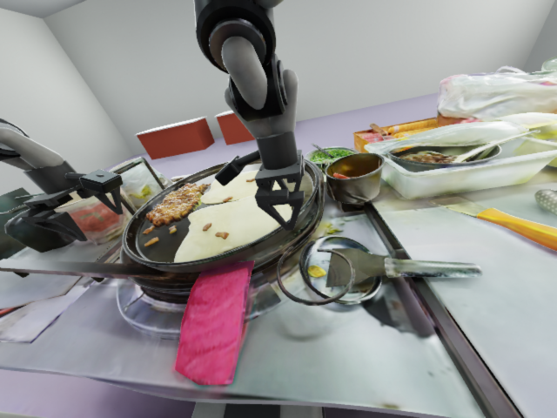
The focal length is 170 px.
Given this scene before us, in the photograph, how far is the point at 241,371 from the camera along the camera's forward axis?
0.841 ft

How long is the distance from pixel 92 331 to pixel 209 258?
297 millimetres

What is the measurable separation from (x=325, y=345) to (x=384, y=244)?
236 millimetres

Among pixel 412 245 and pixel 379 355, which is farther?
pixel 412 245

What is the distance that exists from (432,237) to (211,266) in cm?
43.2

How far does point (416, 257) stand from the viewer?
311 mm

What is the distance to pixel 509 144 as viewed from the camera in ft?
1.423

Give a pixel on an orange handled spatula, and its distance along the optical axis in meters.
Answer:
(499,218), 0.322 meters

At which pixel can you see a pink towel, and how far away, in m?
[205,353], 0.273 m

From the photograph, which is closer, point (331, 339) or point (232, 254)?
point (331, 339)

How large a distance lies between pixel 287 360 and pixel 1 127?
53.9 cm

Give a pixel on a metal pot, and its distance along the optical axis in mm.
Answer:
(368,179), 425 mm

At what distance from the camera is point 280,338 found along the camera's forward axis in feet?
0.919

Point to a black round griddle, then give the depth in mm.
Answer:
[168, 246], 426 mm

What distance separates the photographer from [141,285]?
363mm

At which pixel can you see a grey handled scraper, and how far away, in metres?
(408, 266), 0.290 metres

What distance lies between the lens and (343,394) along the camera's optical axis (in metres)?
0.218

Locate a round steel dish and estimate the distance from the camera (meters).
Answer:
(319, 284), 0.336 meters

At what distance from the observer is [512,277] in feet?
0.841

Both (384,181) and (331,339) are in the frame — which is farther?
(384,181)

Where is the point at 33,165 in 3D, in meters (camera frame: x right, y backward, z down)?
(-0.417, -0.296, -0.073)

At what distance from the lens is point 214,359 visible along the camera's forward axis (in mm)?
267

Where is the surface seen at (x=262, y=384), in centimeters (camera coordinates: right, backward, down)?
(-2.2, -24.0, 24.2)
